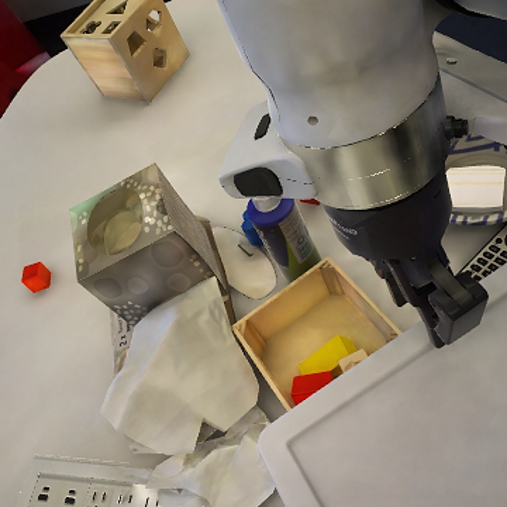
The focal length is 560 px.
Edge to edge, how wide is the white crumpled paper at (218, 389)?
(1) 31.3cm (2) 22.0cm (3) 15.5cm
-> 3
